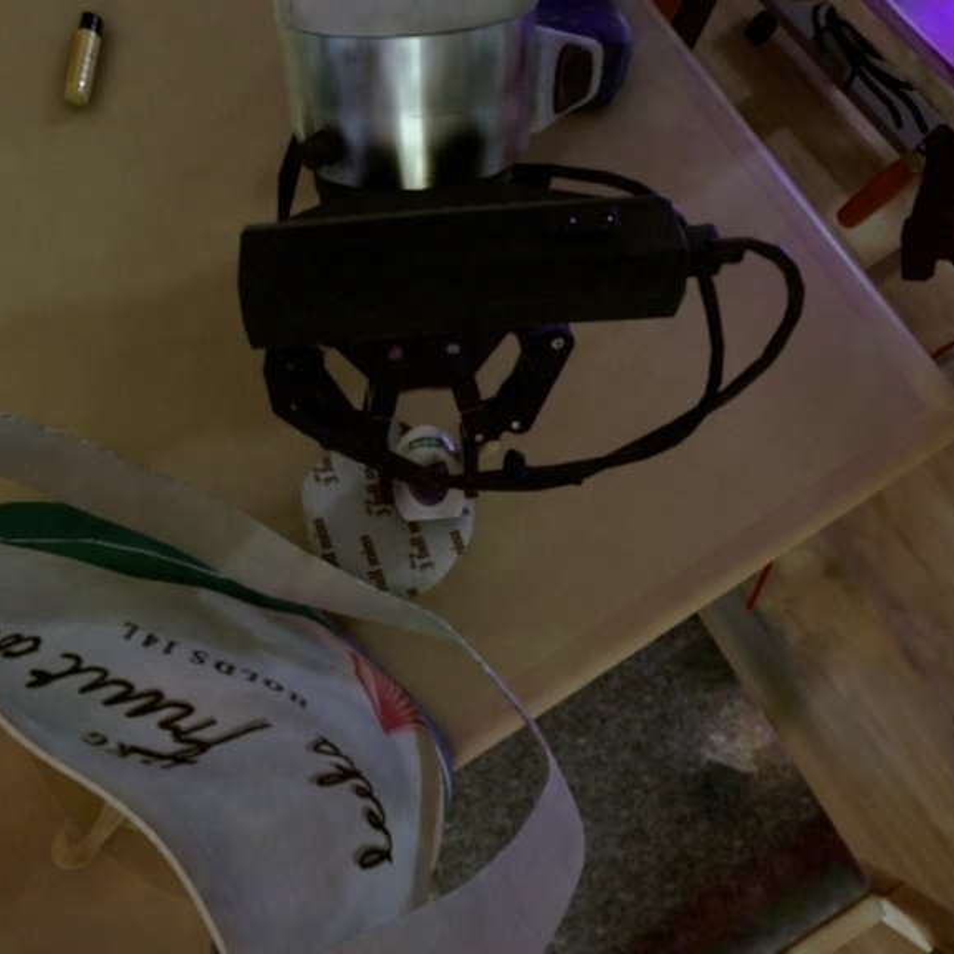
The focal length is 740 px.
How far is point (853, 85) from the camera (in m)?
1.296
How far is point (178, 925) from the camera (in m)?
0.407
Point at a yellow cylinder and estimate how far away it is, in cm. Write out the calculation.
Location: (86, 38)
Edge pixels: (75, 103), (89, 30)
Size in the image = √((89 - 75)² + (103 - 30)²) = 74 px
True size ≈ 5.5 cm
Distance from the camera = focal length × true size / size in the image = 740 × 5.5 / 74 = 55.0 cm
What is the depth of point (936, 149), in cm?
55.6
